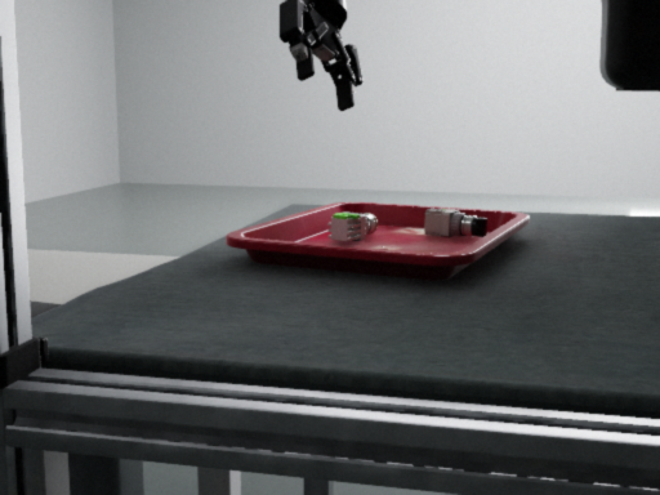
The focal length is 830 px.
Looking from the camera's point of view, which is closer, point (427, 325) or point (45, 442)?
point (45, 442)

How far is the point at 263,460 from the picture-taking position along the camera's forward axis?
48.1 centimetres

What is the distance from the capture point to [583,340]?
579mm

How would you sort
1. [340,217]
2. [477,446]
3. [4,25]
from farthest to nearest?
[340,217] → [4,25] → [477,446]

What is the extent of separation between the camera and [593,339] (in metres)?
0.582

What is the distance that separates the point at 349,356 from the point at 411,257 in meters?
0.211

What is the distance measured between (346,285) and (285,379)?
233 mm

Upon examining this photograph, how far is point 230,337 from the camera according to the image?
0.584 m

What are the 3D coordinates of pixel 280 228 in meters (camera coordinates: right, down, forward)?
(-0.055, -0.021, 0.916)

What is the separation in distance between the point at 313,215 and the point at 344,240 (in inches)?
3.37

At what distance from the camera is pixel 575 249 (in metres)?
0.922

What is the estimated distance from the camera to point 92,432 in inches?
20.19

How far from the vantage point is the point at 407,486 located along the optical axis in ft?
1.524

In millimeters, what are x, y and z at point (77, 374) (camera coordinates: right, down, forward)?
(-162, 82, 535)

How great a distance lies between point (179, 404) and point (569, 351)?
0.846 feet

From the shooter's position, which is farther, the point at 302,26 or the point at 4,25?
the point at 302,26

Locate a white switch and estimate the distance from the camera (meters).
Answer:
[433,222], 0.974 meters

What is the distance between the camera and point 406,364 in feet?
1.729
